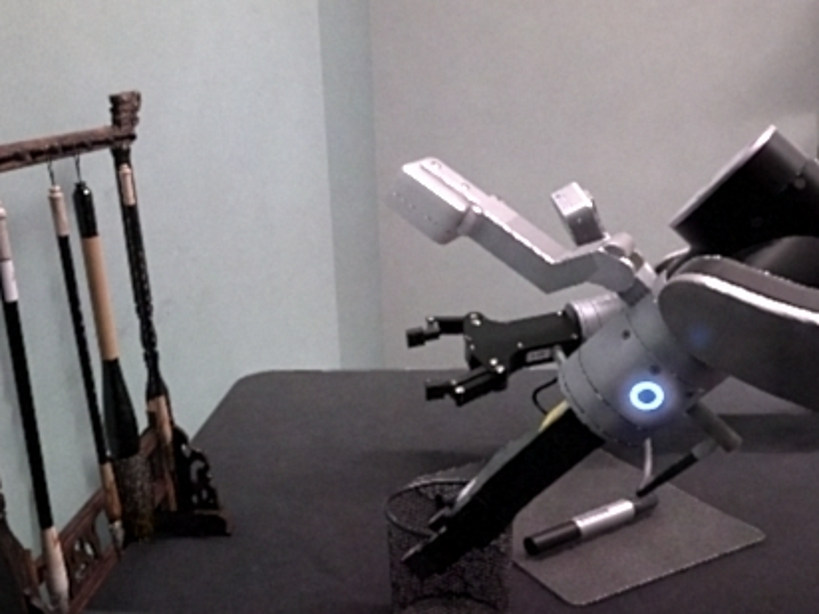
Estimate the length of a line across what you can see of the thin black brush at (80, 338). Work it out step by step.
Actual size: about 26.7 cm
Endpoints: (48, 165), (121, 559)
Size in the image = sqrt((121 - 48)^2 + (559 - 165)^2) = 401 px
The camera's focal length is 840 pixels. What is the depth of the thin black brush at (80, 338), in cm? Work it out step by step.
Depth = focal length * actual size / size in the image = 840 * 26.7 / 401 = 55.9 cm
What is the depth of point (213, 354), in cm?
104.1
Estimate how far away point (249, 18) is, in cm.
120.6
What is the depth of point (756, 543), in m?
0.668
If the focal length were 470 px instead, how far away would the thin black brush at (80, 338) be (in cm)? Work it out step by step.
Depth = focal length * actual size / size in the image = 470 * 26.7 / 401 = 31.3 cm
